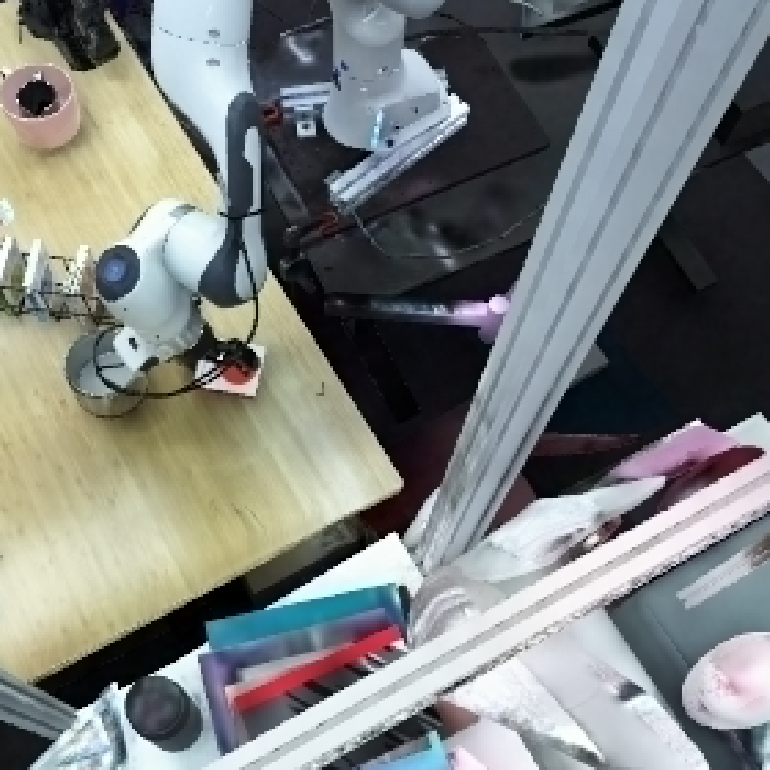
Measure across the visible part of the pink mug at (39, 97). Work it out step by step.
Physical span ≈ 15.0 cm
Opposite edges: (39, 63), (39, 148)
Span in pixels = 148 - 63 = 85 px
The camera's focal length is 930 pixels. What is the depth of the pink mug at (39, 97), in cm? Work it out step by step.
Depth = focal length * physical span / span in pixels = 930 * 15.0 / 85 = 164.1 cm
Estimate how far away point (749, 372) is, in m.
2.33
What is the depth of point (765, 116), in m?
1.66
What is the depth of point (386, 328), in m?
2.37
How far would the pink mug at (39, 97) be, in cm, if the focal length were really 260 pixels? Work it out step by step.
Depth = focal length * physical span / span in pixels = 260 * 15.0 / 85 = 45.9 cm
